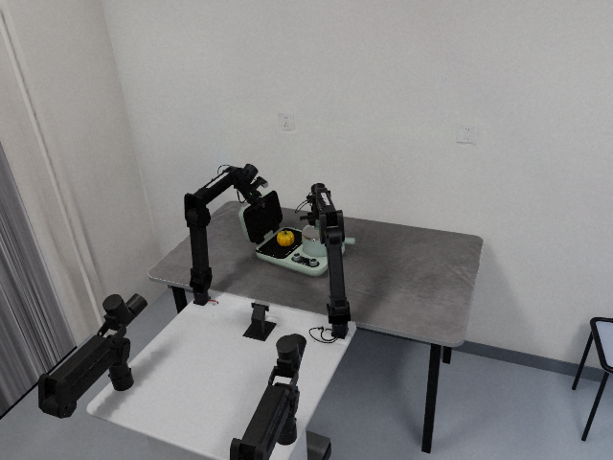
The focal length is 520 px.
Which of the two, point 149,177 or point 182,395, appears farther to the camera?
point 149,177

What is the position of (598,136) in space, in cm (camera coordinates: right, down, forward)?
(116.8, -37.4, 209.0)

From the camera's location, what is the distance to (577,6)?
190.1 cm

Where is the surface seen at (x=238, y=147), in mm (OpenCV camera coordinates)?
(-357, -438, 2762)

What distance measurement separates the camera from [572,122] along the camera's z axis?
209.9cm

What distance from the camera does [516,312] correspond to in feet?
8.64

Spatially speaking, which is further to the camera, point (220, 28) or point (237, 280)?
point (220, 28)

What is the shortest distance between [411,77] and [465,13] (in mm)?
326

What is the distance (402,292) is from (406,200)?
1.887ft

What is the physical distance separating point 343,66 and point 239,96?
571 millimetres

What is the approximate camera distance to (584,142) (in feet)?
6.95

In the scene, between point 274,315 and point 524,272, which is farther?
point 524,272

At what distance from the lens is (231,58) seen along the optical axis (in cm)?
252.4

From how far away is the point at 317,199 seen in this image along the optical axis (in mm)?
2016

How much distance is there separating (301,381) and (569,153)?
1.44 m

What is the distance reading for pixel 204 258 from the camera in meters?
2.08

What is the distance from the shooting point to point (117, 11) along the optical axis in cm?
263.0
